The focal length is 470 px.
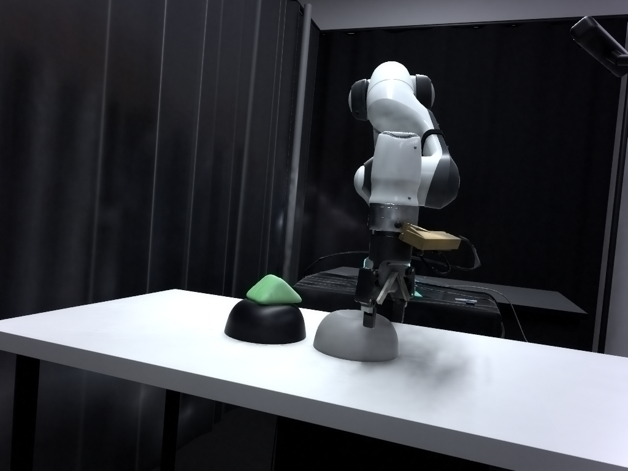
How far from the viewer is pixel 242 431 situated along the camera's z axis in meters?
2.137

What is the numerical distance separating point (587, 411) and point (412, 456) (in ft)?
2.132

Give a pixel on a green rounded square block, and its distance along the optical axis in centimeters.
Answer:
(280,291), 94.7 centimeters

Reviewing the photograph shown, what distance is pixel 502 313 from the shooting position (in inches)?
78.15

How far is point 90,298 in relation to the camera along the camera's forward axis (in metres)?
1.386

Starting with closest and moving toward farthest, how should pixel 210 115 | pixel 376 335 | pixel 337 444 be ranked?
pixel 376 335
pixel 337 444
pixel 210 115

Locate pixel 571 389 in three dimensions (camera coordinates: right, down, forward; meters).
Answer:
(0.429, 0.256, 0.787)

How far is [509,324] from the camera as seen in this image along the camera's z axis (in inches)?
77.83

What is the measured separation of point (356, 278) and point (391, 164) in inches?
34.80

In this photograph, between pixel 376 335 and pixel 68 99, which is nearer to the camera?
pixel 376 335

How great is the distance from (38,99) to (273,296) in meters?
0.809

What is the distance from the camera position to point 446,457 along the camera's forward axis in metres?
1.216

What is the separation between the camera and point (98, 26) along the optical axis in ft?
4.273

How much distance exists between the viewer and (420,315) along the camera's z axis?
123.1 centimetres

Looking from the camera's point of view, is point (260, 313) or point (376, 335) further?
point (260, 313)

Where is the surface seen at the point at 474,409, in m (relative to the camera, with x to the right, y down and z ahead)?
(0.224, 0.244, 0.658)

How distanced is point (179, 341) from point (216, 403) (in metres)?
1.450

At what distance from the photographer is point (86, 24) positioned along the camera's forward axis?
128.0 cm
